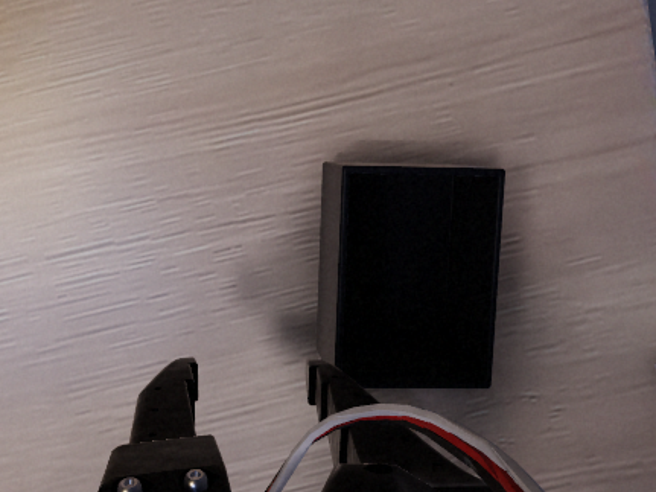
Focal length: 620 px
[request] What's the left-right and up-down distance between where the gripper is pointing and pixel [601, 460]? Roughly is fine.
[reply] 0.14 metres right and 0.07 metres down
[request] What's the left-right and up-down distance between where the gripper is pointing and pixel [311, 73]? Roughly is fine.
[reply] 0.02 metres right and 0.08 metres up
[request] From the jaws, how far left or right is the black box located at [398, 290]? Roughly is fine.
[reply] 0.06 metres right
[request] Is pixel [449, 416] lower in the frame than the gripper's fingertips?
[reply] yes
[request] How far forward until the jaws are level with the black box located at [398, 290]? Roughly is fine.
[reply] about 0.06 metres
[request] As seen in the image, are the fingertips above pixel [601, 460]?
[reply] yes
